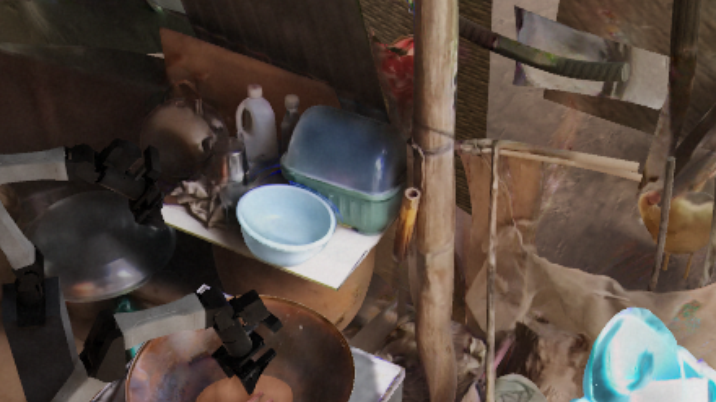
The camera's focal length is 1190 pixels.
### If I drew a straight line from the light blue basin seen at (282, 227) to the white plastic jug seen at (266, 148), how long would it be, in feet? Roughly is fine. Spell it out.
One foot.

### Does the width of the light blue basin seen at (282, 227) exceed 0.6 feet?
Yep.

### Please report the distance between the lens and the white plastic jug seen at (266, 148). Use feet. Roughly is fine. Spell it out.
Eleven feet.

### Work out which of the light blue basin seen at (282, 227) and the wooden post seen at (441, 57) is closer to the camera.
The wooden post.

